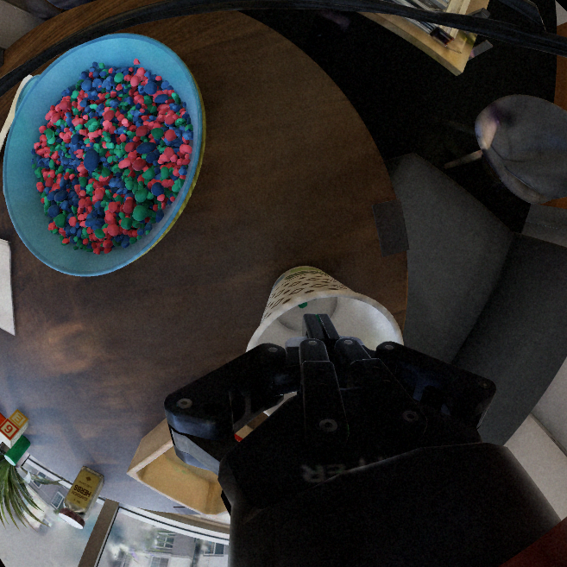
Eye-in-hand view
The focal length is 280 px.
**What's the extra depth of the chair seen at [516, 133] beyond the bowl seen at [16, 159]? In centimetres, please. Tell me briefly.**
That's about 58.5 centimeters.

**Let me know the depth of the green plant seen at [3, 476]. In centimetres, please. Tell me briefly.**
Around 37.6 centimeters.

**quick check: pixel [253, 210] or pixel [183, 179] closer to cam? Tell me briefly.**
Pixel [183, 179], it seems.

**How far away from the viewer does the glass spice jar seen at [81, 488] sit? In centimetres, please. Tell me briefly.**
Around 28.2 centimeters.

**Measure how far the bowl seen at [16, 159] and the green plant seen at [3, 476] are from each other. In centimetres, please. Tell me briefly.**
They're about 90.7 centimeters apart.

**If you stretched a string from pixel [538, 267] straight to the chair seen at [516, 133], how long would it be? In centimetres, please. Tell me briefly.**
I'd say 51.4 centimeters.

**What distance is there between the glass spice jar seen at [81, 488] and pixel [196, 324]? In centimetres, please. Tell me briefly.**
It's about 37.4 centimeters.

